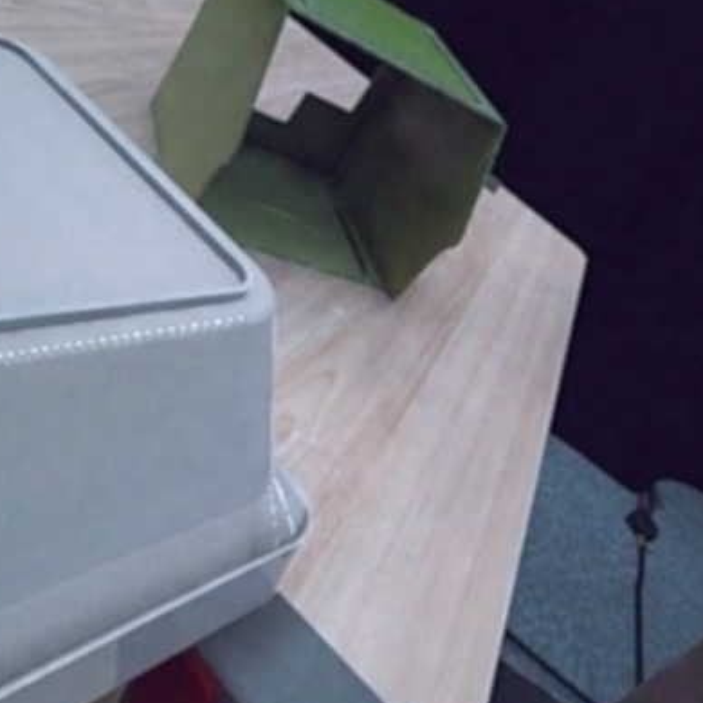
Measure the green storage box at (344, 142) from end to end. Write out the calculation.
Physical span ~ 19.2 cm
Opposite edges: (182, 43), (470, 219)
Span in the image = sqrt((470 - 182)**2 + (219 - 43)**2) = 338 px
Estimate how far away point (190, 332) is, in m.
0.149
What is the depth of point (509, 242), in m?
0.702
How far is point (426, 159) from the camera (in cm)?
48.0
